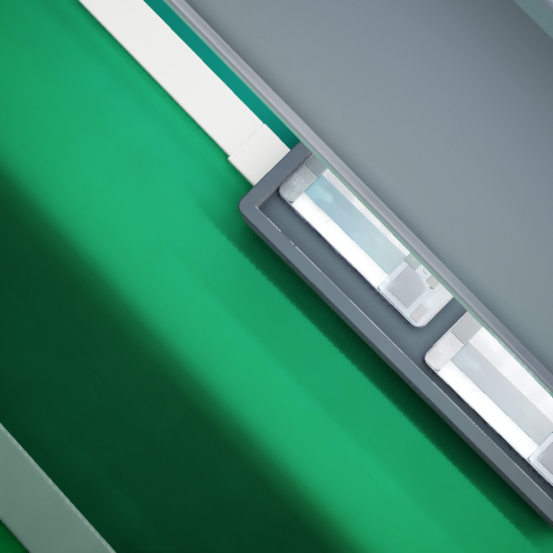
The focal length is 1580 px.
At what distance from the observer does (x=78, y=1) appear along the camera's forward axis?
4.500 feet

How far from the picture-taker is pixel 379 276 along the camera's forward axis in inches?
49.84

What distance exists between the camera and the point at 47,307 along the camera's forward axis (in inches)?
52.69

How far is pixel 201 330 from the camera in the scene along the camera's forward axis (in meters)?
1.33

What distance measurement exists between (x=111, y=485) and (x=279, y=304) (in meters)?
0.21

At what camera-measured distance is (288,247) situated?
1266 millimetres

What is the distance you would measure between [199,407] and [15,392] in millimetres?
156

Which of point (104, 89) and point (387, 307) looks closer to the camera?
point (387, 307)

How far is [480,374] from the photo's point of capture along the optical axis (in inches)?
49.21

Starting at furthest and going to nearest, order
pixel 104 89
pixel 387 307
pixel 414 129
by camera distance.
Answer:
1. pixel 104 89
2. pixel 387 307
3. pixel 414 129

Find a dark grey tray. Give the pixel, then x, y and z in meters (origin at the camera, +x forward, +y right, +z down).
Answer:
(380,331), at (1.252, 0.082, 0.044)

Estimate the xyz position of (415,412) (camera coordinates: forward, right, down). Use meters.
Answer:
(1.306, 0.115, 0.112)

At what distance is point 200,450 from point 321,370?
0.12 metres

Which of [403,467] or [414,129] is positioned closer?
[414,129]

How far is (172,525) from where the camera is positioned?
1.31 metres

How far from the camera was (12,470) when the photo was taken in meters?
1.31

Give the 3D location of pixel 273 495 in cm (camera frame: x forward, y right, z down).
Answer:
(130.5, -0.3, 18.1)

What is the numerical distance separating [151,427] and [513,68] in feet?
2.94
